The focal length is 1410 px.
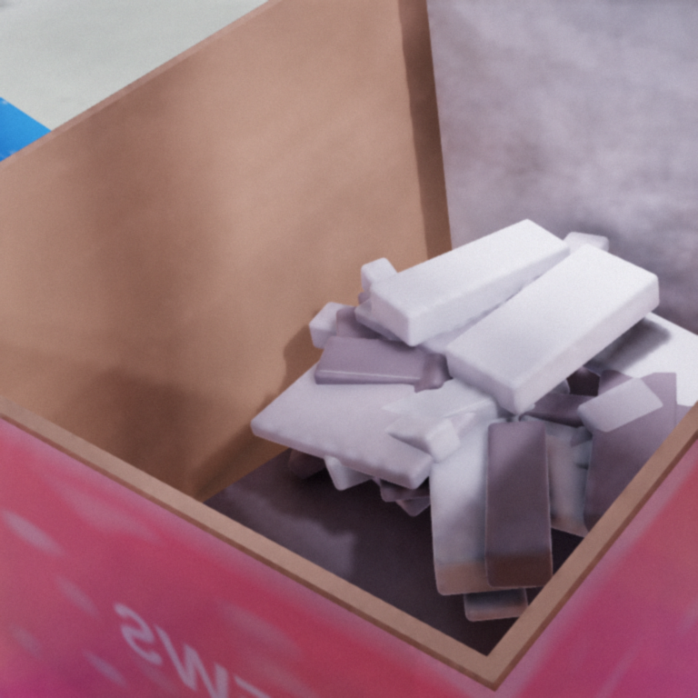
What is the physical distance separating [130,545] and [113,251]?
0.530 ft

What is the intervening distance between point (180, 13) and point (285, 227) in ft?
3.160

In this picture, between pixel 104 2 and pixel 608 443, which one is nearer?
pixel 608 443

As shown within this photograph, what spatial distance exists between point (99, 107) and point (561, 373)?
163 mm

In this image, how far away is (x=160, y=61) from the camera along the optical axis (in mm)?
1330

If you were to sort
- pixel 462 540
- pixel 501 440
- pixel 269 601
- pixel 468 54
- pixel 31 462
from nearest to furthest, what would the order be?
pixel 269 601, pixel 31 462, pixel 462 540, pixel 501 440, pixel 468 54

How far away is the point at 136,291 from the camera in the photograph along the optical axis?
459 millimetres

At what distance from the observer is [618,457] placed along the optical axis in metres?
0.420

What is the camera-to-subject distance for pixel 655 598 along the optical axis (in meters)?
0.286

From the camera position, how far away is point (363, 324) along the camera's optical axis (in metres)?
0.490

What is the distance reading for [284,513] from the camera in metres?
0.476

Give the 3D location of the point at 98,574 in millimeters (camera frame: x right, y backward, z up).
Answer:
(-58, -325, -52)

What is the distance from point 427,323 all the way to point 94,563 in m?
0.172

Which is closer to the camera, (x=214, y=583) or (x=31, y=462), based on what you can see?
(x=214, y=583)

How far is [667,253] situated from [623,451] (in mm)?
103

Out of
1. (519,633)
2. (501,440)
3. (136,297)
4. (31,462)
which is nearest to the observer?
(519,633)

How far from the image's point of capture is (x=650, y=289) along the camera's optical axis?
45.5 centimetres

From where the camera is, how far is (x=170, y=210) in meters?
0.459

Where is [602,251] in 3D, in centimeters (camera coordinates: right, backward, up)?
(8.4, -47.0, 3.2)

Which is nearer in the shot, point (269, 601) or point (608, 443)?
point (269, 601)

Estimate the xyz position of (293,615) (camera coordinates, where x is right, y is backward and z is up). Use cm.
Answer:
(-1.1, -27.0, -5.1)

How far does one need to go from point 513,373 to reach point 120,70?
3.182 feet

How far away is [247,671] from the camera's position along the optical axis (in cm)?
29.9
